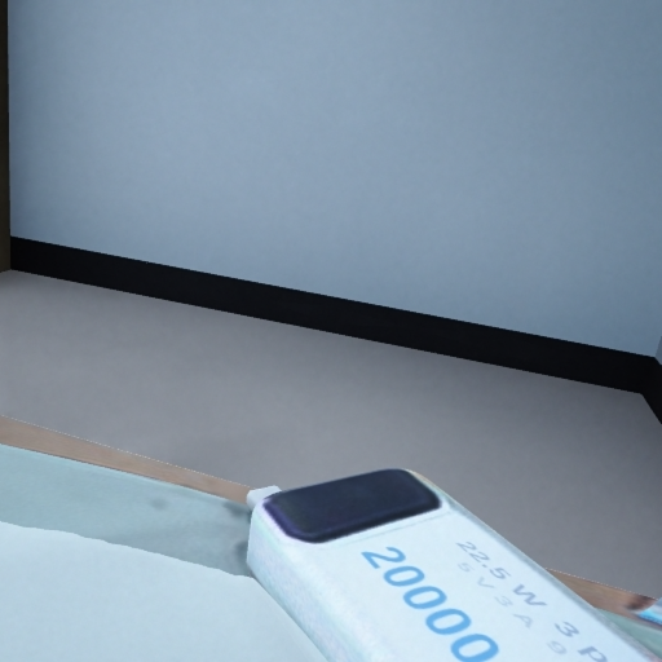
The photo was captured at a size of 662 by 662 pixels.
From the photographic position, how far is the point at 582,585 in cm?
24.4

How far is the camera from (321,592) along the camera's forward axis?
179 millimetres

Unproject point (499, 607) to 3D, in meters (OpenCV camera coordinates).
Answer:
(0.046, 0.076, 0.181)

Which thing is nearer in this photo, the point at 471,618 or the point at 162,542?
the point at 471,618

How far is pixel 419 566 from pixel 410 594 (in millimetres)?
13

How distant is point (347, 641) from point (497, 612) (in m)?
0.043

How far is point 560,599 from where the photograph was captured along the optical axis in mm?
187

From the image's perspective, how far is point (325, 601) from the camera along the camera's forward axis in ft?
0.580

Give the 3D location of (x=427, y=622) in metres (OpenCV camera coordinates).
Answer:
(0.025, 0.076, 0.171)

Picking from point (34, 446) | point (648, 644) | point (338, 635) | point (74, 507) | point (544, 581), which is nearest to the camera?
point (338, 635)

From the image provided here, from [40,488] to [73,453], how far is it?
0.030 meters

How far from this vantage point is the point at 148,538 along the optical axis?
22.8 cm

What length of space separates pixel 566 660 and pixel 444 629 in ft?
0.102

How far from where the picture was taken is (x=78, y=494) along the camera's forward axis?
0.250 meters

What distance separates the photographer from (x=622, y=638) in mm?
176

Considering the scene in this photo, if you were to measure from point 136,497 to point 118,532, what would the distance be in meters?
0.024

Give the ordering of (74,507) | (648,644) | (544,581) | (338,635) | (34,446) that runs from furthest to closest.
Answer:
(34,446) → (74,507) → (648,644) → (544,581) → (338,635)

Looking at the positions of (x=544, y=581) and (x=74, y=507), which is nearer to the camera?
(x=544, y=581)

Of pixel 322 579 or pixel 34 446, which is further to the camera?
pixel 34 446

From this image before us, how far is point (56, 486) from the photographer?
0.830 ft

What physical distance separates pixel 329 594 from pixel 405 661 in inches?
1.12

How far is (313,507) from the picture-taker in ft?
0.703

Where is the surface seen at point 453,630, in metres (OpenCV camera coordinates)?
(0.032, 0.077, 0.170)
